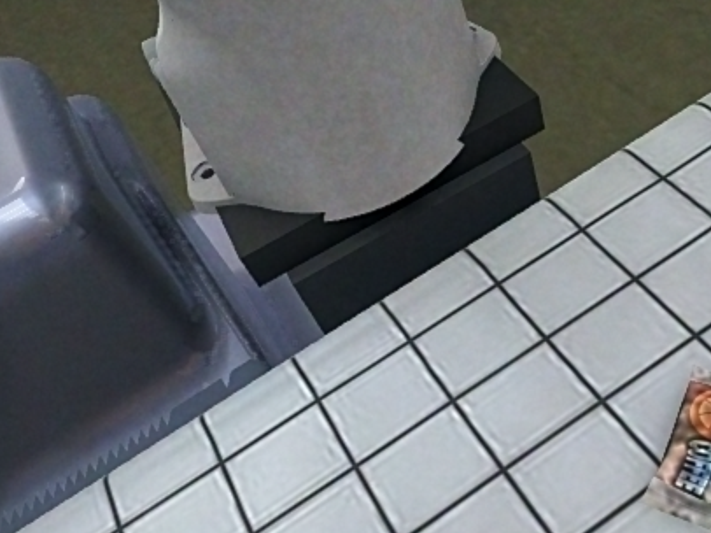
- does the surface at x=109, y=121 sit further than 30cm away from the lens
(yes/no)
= Yes
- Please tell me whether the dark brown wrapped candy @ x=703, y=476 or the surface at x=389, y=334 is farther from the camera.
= surface at x=389, y=334
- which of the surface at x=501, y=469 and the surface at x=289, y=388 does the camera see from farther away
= surface at x=289, y=388
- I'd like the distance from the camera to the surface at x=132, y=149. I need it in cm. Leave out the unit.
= 63.3
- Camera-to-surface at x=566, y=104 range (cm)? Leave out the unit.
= 147.8
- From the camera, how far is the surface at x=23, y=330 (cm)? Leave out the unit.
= 49.9
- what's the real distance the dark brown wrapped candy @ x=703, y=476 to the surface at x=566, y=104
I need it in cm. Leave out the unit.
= 130.8
